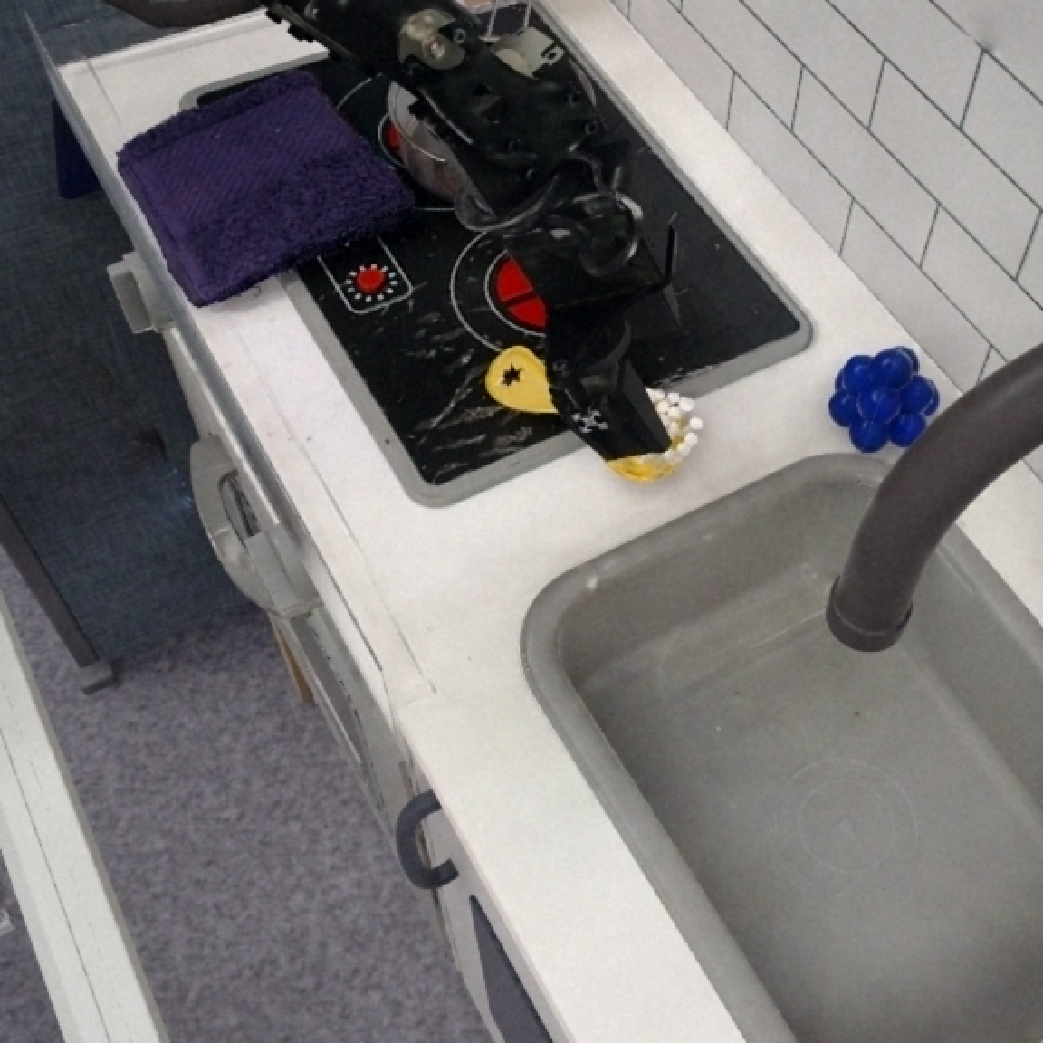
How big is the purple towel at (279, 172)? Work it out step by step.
True size ≈ 10.2 cm
Edge pixels: (153, 233), (358, 135)
Apparent size = √((358 − 153)² + (233 − 135)²) = 227 px
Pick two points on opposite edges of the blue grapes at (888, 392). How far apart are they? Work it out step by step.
True size ≈ 4.2 cm
Edge pixels: (849, 432), (919, 362)
Apparent size = √((919 − 849)² + (432 − 362)²) = 99 px
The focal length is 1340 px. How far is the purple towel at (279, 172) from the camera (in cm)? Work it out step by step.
Distance = focal length × true size ÷ apparent size = 1340 × 10.2 ÷ 227 = 60.2 cm
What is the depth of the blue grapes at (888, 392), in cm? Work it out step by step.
Distance = focal length × true size ÷ apparent size = 1340 × 4.2 ÷ 99 = 56.8 cm
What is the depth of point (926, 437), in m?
0.37
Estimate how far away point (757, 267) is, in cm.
61.7
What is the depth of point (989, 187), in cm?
51.7
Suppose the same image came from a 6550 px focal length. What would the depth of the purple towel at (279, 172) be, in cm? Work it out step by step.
Distance = focal length × true size ÷ apparent size = 6550 × 10.2 ÷ 227 = 294.3 cm
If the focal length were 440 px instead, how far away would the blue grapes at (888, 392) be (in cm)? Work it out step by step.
Distance = focal length × true size ÷ apparent size = 440 × 4.2 ÷ 99 = 18.7 cm
